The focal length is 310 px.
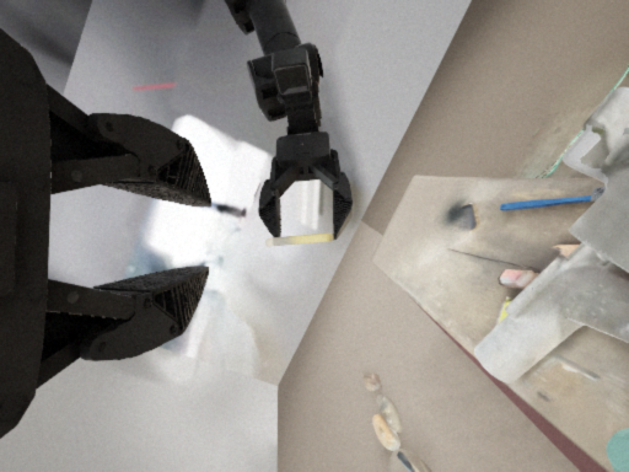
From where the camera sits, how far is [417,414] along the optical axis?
1.426 metres

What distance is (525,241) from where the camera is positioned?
440mm

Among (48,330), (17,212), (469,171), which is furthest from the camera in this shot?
(469,171)

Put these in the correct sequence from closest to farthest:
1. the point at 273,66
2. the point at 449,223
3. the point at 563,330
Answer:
the point at 563,330
the point at 273,66
the point at 449,223

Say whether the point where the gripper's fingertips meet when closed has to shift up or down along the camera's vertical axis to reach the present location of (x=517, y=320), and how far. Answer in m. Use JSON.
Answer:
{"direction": "down", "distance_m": 0.093}

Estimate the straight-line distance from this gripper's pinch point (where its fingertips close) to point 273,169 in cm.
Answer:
28.5

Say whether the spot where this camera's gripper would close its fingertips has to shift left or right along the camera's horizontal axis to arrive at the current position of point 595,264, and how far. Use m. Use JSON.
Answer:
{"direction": "right", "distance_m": 0.336}

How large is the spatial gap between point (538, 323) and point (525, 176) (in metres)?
1.357

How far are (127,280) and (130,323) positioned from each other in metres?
0.034

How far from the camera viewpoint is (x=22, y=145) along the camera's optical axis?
6.2cm

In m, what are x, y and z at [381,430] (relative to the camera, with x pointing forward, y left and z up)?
(1.537, -0.333, -0.968)

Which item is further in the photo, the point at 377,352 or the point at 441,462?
the point at 377,352

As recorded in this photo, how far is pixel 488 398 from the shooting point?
1133 millimetres

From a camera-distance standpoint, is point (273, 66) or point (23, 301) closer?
point (23, 301)

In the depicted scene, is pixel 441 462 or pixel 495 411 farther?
pixel 441 462

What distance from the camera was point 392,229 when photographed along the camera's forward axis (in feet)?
2.856

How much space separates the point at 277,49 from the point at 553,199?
49.1 centimetres

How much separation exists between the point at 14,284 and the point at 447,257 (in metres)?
0.614

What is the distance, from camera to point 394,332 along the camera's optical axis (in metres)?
1.866

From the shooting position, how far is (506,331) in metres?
0.349

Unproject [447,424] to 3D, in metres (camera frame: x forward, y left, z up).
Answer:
(1.250, -0.539, -0.762)

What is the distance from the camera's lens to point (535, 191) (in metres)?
0.461

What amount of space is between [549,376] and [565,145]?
1.327m

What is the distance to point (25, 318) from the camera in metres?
0.064

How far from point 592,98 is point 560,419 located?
147.6cm

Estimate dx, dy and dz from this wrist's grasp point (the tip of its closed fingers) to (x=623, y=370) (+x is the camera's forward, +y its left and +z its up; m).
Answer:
(0.087, -0.353, -0.123)

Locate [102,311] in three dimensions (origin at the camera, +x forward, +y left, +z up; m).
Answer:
(0.101, 0.069, -0.025)
